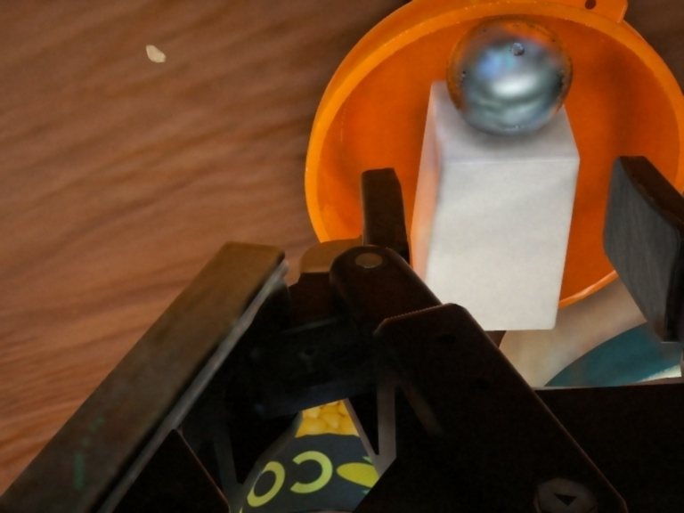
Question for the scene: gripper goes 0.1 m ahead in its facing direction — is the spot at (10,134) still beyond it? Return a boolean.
False
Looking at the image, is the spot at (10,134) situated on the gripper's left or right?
Left
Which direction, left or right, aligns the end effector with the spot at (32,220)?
Left
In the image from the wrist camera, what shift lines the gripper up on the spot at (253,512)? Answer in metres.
Left: 0.059 m, down: 0.106 m
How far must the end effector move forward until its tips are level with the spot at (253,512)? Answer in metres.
0.015 m
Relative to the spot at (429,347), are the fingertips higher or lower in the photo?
Higher
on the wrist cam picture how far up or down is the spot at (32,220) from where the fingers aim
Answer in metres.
Down: 0.030 m
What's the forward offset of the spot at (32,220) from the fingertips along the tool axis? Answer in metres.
0.053 m
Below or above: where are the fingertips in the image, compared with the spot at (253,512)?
Above
